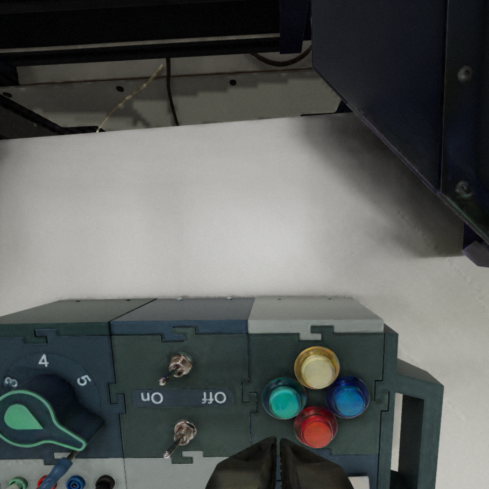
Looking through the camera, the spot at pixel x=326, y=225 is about 25.1 centimetres away.
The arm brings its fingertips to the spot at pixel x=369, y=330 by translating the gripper 6.7 centimetres right, 7.1 centimetres up and 2.0 centimetres forward.
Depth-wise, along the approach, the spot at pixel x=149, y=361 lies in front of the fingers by 2.5 centimetres.
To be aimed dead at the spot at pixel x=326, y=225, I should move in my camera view up.
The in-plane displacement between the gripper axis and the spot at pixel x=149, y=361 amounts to 9.5 centimetres left and 4.8 centimetres up.
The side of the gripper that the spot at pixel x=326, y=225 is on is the right.
